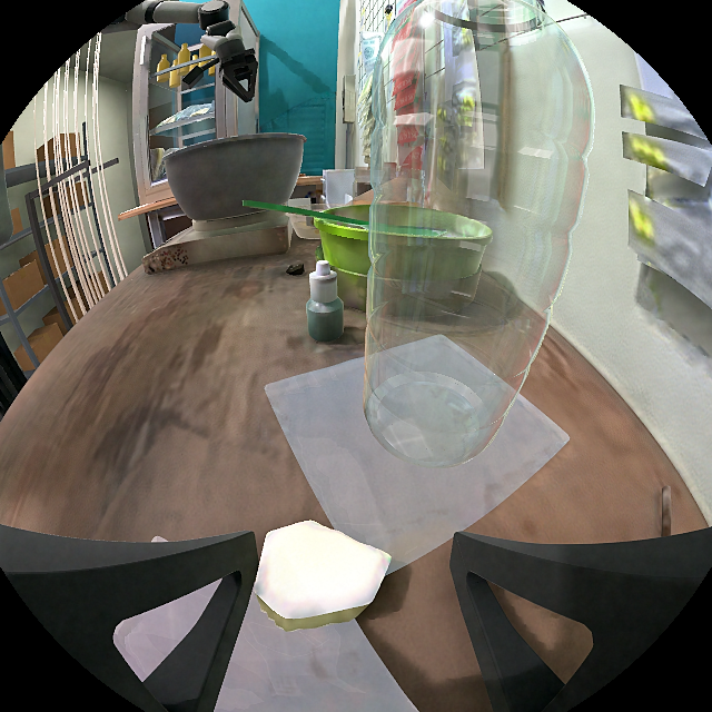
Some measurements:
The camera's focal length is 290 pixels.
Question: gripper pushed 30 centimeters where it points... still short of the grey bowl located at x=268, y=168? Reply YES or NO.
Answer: NO

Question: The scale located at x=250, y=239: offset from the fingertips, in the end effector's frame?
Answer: left by 13.0 centimeters / up by 22.3 centimeters / forward by 23.0 centimeters

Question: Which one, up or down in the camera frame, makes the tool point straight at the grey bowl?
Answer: up

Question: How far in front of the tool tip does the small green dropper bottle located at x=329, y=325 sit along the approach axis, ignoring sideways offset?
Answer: 9.9 centimeters

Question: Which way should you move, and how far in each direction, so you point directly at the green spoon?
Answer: left by 0.4 centimeters / up by 17.7 centimeters

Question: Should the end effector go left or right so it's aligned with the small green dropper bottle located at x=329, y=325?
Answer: left

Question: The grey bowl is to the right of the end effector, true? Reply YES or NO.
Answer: NO

